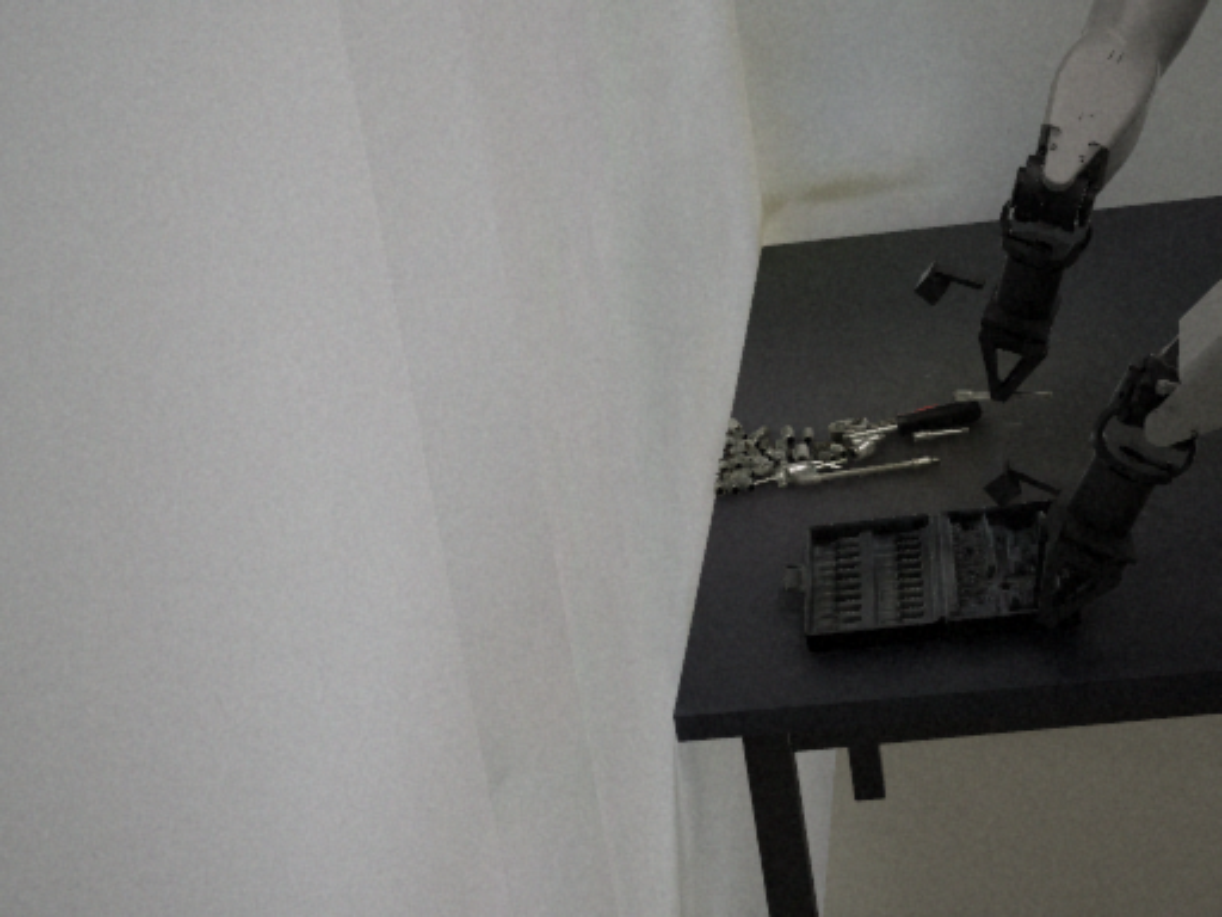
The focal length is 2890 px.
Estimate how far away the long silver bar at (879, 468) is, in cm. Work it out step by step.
Physical size: about 14.4 cm
Opposite edges: (795, 481), (940, 459)
Size in the image = sqrt((940 - 795)^2 + (481 - 459)^2) = 147 px
Distance = focal length * physical size / size in the image = 2890 * 14.4 / 147 = 283.1 cm
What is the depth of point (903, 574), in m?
2.607
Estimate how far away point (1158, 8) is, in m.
2.765
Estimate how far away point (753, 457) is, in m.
2.916
